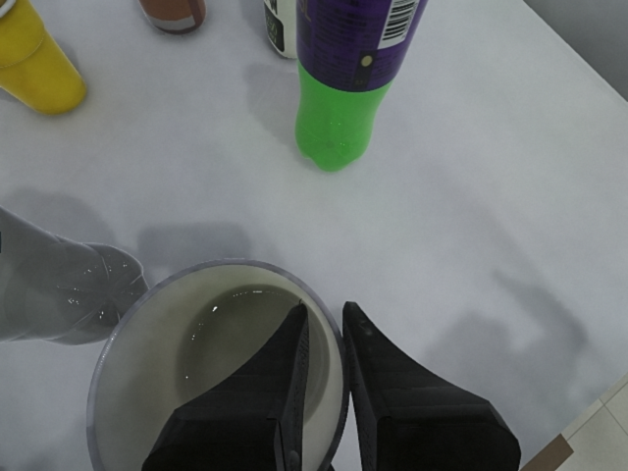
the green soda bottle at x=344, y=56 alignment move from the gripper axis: 9 mm right and 112 mm up
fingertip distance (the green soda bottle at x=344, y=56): 122 mm
